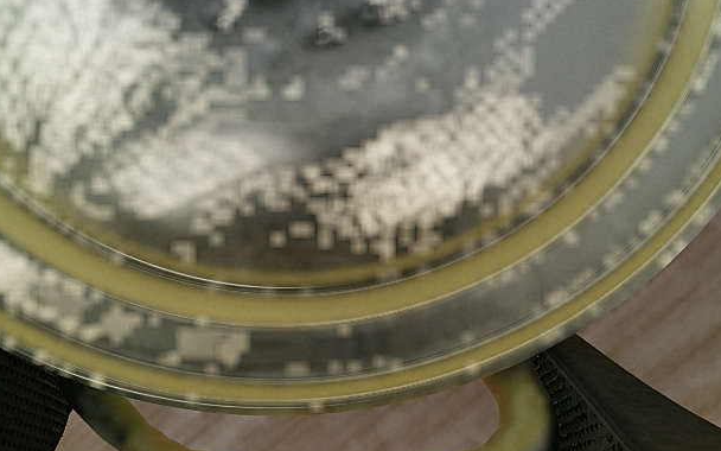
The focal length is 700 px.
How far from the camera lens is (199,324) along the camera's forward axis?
10.0cm

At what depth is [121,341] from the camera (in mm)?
100

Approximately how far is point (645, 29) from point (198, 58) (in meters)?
0.069

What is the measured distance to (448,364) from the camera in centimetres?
9.7

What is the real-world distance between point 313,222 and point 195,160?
1.9cm

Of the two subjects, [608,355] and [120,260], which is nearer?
[120,260]

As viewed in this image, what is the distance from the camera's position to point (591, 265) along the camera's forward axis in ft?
0.332

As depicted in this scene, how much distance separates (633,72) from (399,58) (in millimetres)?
38

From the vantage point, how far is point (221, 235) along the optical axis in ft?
0.341

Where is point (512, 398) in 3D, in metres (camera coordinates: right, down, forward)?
(0.022, 0.025, 0.101)

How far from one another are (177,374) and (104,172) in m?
0.032

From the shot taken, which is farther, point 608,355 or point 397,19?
point 608,355

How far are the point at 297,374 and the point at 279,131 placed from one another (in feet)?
0.115

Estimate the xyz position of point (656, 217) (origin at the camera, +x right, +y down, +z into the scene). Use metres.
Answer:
(0.043, -0.001, 0.102)

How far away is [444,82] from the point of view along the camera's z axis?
102mm

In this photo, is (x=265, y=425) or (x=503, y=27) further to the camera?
(x=265, y=425)

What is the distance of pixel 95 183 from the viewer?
0.104m

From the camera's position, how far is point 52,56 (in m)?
0.102

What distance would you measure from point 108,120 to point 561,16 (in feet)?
0.225

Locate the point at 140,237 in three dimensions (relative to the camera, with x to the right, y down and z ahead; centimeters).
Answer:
(-3.3, 0.2, 10.5)

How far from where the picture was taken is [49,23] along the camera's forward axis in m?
0.102
